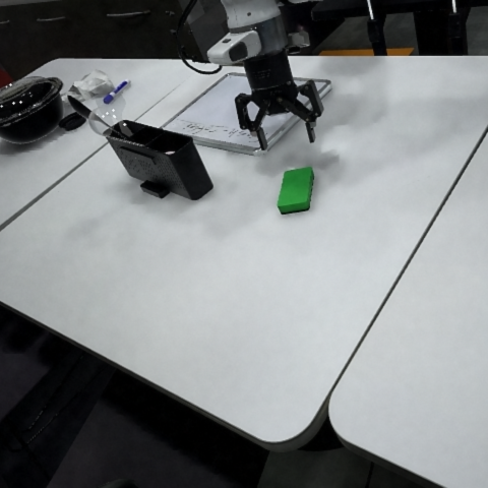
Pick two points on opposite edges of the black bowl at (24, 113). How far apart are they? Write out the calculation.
True span ~ 19.4 cm
Opposite edges: (29, 77), (29, 142)
Span in the image = 142 - 77 = 65 px
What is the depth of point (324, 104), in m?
1.14
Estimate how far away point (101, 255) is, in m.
0.96
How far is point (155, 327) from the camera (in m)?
0.79
